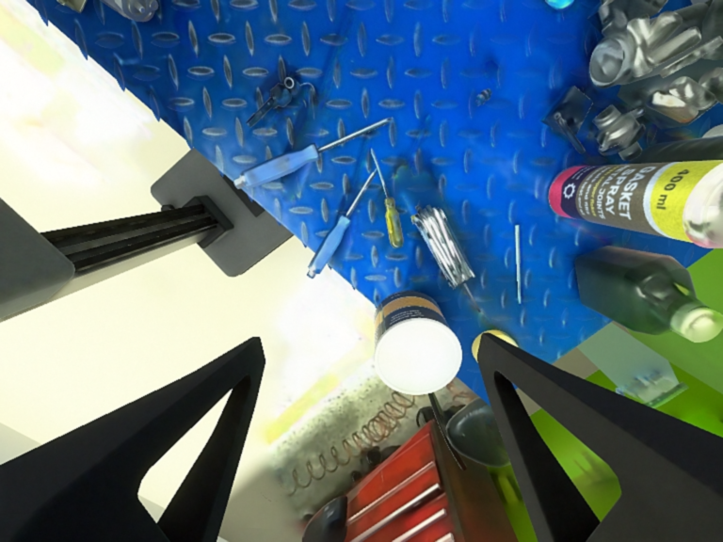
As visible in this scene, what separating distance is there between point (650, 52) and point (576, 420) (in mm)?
372

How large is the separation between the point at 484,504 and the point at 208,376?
5.604 feet

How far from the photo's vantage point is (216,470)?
0.278 feet

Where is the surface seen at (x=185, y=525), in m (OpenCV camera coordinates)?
(-0.049, 0.070, 0.077)

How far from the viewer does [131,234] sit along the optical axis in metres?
0.663

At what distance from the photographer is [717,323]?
263 mm

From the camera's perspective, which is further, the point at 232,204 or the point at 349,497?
the point at 349,497

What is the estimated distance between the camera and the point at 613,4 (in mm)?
256

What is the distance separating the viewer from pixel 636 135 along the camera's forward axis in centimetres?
29.9

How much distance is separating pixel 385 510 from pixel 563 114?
1697 mm

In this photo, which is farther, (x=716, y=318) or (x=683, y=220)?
(x=716, y=318)

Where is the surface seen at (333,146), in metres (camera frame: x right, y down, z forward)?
(-0.033, -0.149, 0.332)

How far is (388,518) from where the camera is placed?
1290 mm

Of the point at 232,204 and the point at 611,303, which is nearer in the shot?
the point at 611,303

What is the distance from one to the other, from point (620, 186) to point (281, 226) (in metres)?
1.025

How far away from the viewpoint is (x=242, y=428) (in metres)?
0.096

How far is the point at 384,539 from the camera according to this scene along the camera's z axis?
1251 mm
